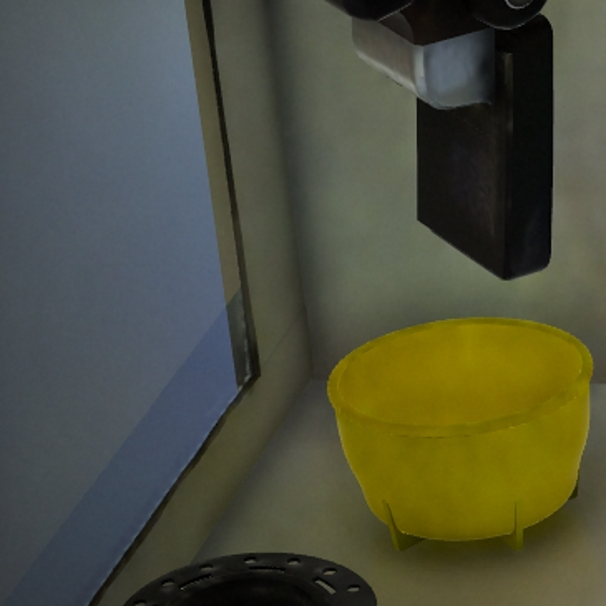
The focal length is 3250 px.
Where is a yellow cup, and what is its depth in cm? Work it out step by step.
Position in the image: (427, 419)
Endpoints: (338, 434), (587, 434)
Size in the image = 587 − 338 = 249 px
Actual size ≈ 5.4 cm
Distance = focal length × actual size ÷ size in the image = 3250 × 5.4 ÷ 249 = 70.5 cm
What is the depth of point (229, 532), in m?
0.733
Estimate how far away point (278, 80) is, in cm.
77.4
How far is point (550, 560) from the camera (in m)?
0.708
